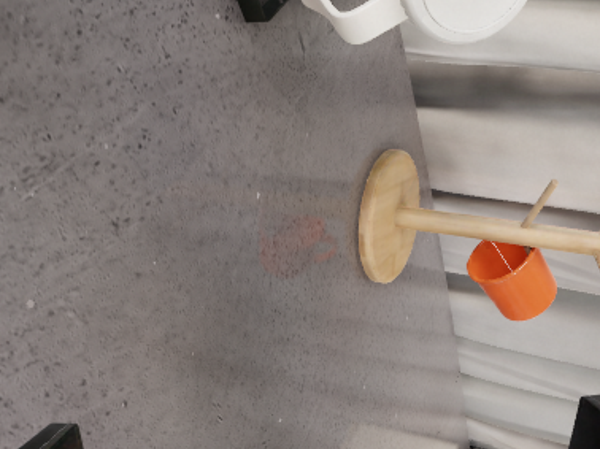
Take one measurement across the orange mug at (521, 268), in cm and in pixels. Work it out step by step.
Real size ≈ 6.5 cm
Endpoints: (488, 297), (541, 252)
Size in pixels = √((541 − 488)² + (297 − 252)²) = 70 px
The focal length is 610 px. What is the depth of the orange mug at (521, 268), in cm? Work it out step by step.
Distance from the camera = focal length × real size ÷ size in pixels = 610 × 6.5 ÷ 70 = 56.6 cm
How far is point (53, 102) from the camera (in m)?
0.231
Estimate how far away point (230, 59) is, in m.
0.337
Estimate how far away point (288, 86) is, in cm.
39.8
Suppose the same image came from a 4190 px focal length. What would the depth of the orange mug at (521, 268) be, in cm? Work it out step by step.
Distance from the camera = focal length × real size ÷ size in pixels = 4190 × 6.5 ÷ 70 = 389.1 cm
